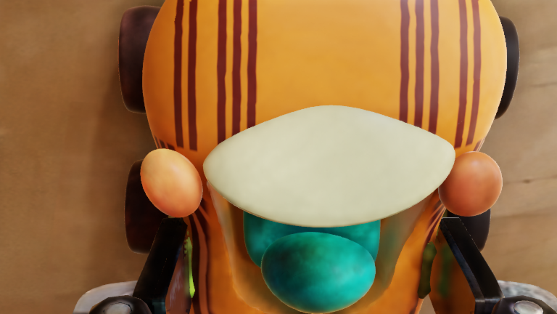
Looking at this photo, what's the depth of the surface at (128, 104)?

16.2 cm

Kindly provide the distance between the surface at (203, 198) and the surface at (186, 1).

4.3 cm

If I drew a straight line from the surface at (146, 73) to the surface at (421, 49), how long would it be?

5.8 cm

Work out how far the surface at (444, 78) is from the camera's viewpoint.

12.7 cm

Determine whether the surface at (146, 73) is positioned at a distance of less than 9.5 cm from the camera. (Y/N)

N

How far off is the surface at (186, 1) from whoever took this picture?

13.2 cm

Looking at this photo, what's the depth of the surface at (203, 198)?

14.2 cm

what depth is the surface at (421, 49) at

12.6 cm

